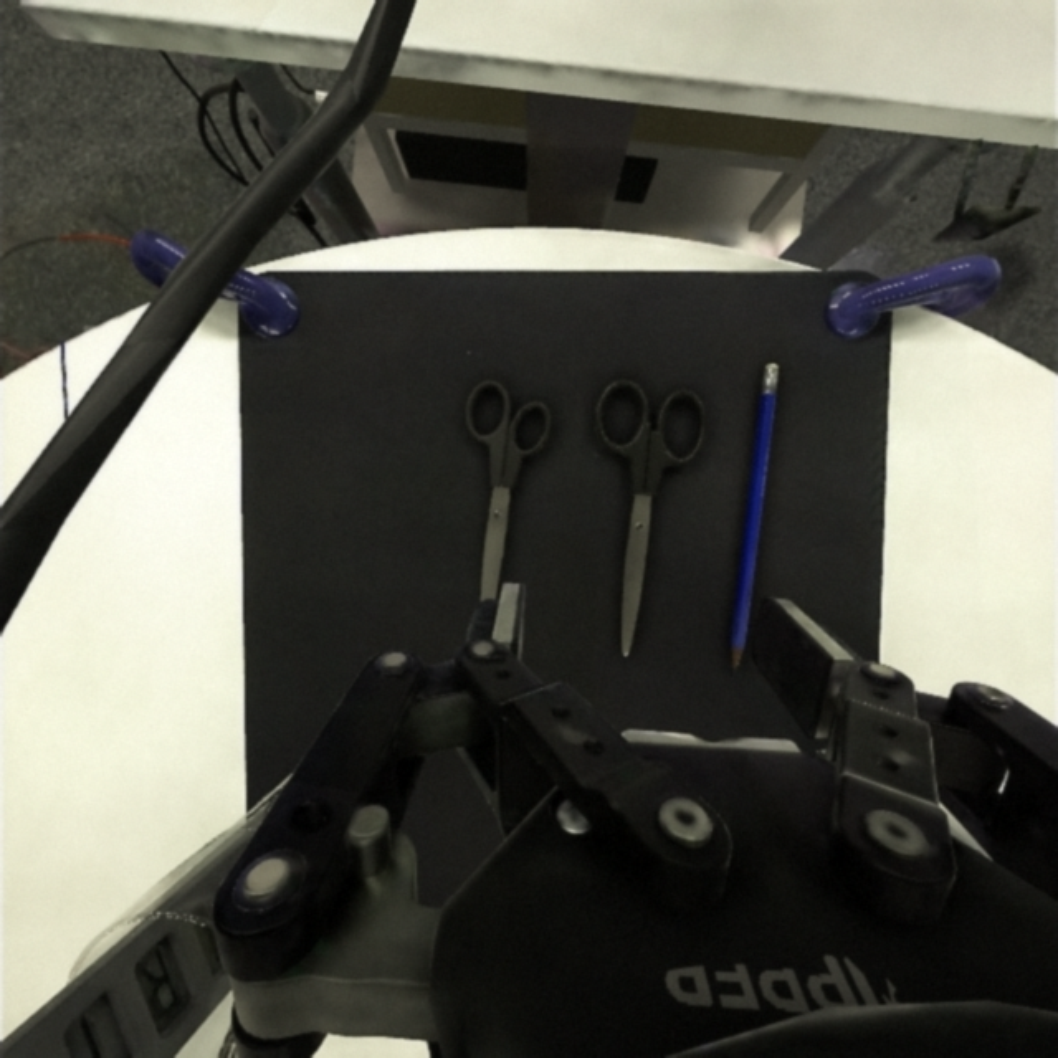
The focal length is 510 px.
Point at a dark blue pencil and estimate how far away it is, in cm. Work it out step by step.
Pixel: (762, 458)
Edge pixels: (734, 672), (772, 363)
Size in the image = sqrt((772 - 734)^2 + (672 - 363)^2) = 311 px
Actual size ≈ 17.4 cm
Distance from the camera = focal length * actual size / size in the image = 510 * 17.4 / 311 = 28.5 cm
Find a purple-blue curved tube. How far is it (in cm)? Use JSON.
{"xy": [931, 283], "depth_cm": 25.8}
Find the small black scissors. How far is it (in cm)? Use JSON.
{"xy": [509, 476], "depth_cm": 28.5}
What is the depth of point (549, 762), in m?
0.077
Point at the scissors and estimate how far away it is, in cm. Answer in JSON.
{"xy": [645, 457], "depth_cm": 28.3}
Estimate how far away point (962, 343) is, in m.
0.288
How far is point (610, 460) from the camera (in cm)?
29.1
